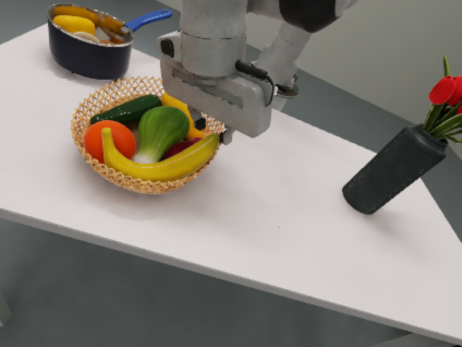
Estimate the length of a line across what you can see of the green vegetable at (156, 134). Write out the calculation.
True size ≈ 8.2 cm
Edge pixels: (137, 130), (181, 140)
Apparent size = √((181 − 137)² + (140 − 130)²) = 45 px
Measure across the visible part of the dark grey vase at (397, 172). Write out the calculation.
True size ≈ 9.3 cm
Edge pixels: (380, 150), (408, 186)
Apparent size = √((408 − 380)² + (186 − 150)²) = 46 px
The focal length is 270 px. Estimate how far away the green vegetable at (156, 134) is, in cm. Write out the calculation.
Depth = focal length × true size ÷ apparent size = 270 × 8.2 ÷ 45 = 49.2 cm
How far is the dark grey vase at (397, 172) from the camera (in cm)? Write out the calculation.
Depth = focal length × true size ÷ apparent size = 270 × 9.3 ÷ 46 = 54.6 cm
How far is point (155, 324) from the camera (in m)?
1.020
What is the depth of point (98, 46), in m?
0.534
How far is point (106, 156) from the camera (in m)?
0.382
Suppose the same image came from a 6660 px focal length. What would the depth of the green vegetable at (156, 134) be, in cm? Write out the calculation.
Depth = focal length × true size ÷ apparent size = 6660 × 8.2 ÷ 45 = 1213.6 cm
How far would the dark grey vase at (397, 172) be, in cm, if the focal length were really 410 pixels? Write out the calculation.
Depth = focal length × true size ÷ apparent size = 410 × 9.3 ÷ 46 = 82.9 cm
